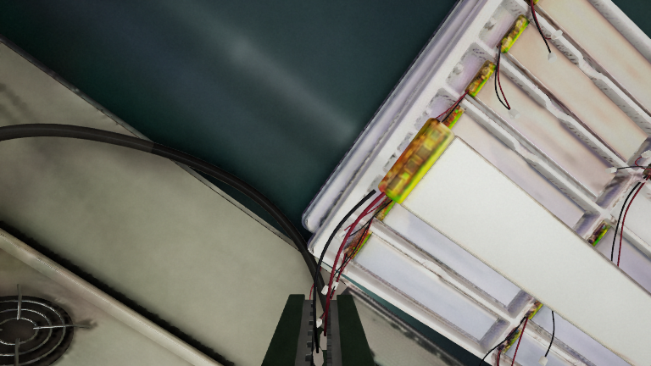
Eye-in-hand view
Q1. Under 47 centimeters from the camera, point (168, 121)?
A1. Yes.

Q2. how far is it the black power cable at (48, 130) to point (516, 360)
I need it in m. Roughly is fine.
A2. About 0.34 meters.

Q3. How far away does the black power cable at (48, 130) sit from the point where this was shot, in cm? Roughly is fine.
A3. 15 centimeters from the camera.

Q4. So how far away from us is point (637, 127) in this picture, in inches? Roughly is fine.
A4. Roughly 8 inches from the viewpoint.

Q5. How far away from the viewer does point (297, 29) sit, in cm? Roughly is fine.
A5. The depth is 19 centimeters.

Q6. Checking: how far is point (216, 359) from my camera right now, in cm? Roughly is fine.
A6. 22 centimeters or so.

